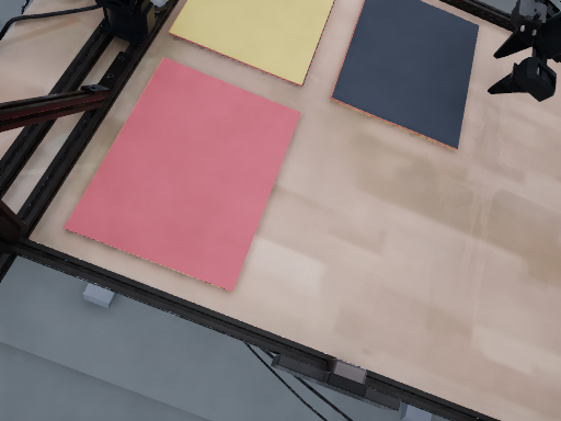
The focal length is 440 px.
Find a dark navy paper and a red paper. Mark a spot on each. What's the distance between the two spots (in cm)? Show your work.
Dark navy paper: at (393, 52), depth: about 78.2 cm
Red paper: at (187, 206), depth: about 59.5 cm
Difference across the image: about 43.1 cm
Depth difference = 78.2 - 59.5 = 18.7 cm
Straight-line distance = sqrt(difference across the image^2 + depth difference^2) = sqrt(43.1^2 + 18.7^2) = 47.0 cm
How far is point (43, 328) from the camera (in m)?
1.228
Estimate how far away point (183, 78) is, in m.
0.671
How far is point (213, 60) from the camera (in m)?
0.702
